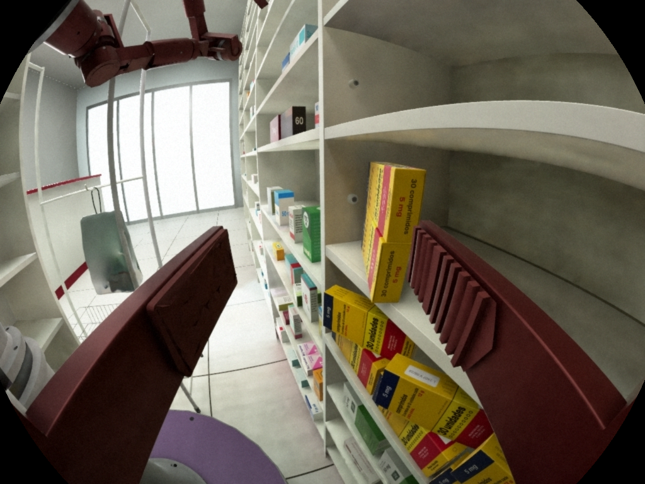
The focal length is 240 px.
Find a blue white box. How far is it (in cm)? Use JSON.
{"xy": [283, 196], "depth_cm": 60.0}
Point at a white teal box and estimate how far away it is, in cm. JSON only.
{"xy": [310, 295], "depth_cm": 45.1}
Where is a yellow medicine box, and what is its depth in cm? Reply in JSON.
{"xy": [387, 267], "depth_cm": 17.2}
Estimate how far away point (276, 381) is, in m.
0.901
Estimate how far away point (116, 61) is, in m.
0.246
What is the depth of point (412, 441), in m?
0.164
